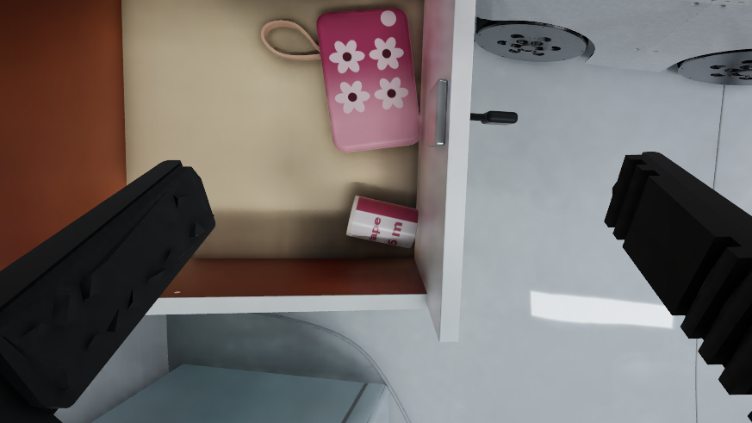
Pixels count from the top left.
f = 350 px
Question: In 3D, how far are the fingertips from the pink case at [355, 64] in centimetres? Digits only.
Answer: 28.7

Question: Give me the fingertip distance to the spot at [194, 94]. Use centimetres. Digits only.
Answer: 35.5

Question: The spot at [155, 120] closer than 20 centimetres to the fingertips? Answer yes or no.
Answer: No.

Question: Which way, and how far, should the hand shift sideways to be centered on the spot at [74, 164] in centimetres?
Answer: left: 27.2

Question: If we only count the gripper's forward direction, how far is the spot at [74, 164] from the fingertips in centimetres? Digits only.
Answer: 18.7

